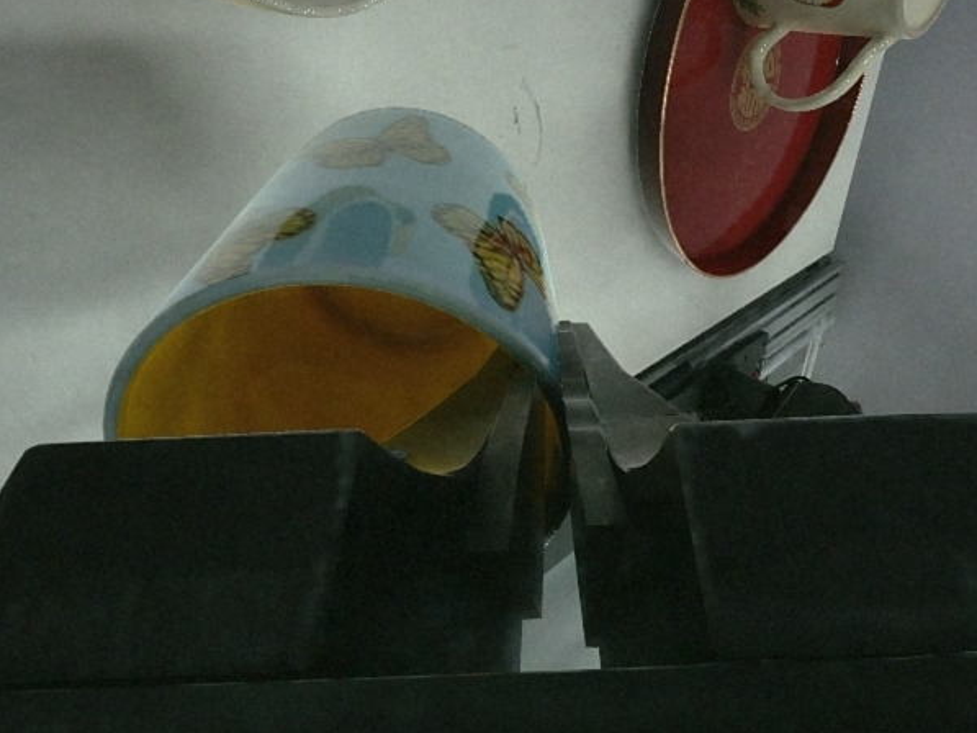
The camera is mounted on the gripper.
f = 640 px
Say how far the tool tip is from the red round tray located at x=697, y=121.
Something like 37.2 centimeters.

